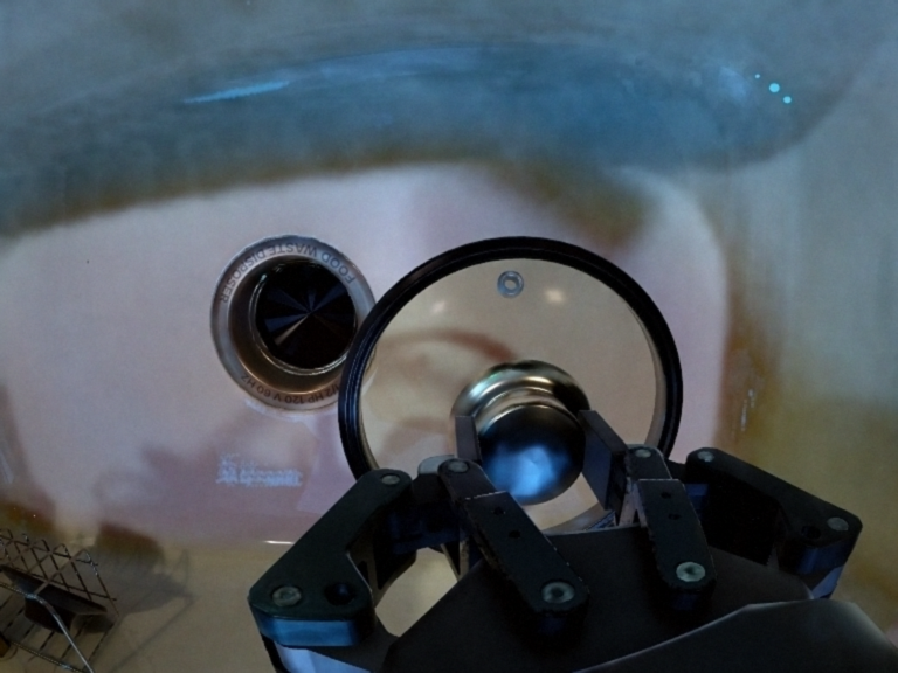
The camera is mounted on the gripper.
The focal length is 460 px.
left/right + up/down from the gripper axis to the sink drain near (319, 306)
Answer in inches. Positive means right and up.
(-4.7, 1.0)
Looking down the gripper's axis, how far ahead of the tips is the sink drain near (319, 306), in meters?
0.173
